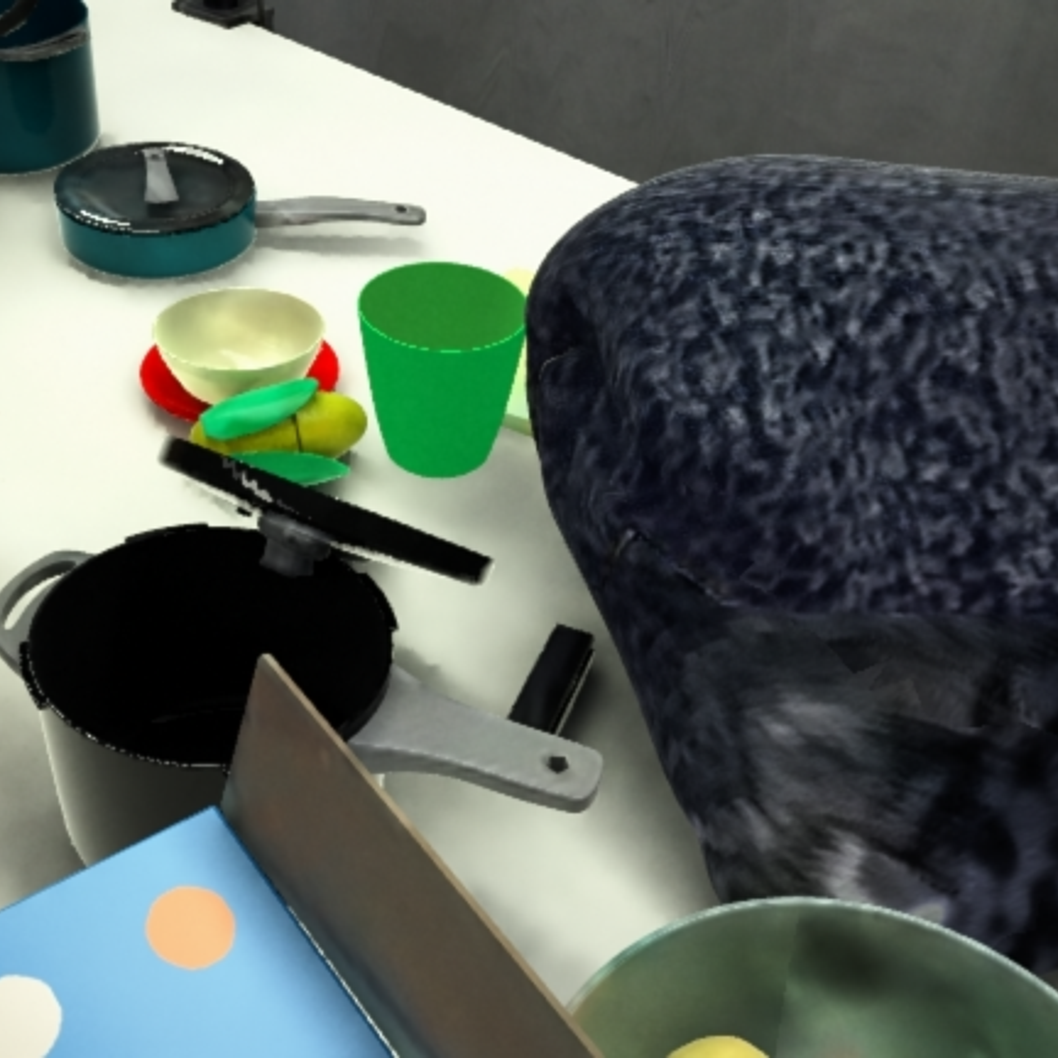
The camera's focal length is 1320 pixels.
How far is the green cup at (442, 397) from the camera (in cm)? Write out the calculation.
True size ≈ 10.1 cm
Edge pixels: (442, 262), (442, 477)
Size in the image = 477 − 262 = 215 px
Distance = focal length × true size / size in the image = 1320 × 10.1 / 215 = 62.0 cm
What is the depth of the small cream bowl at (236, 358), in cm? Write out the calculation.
True size ≈ 8.2 cm
Edge pixels: (164, 361), (320, 315)
Size in the image = √((320 − 164)² + (361 − 315)²) = 163 px
Distance = focal length × true size / size in the image = 1320 × 8.2 / 163 = 66.4 cm
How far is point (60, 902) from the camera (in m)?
0.25
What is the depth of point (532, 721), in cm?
48.7
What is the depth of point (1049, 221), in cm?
50.1
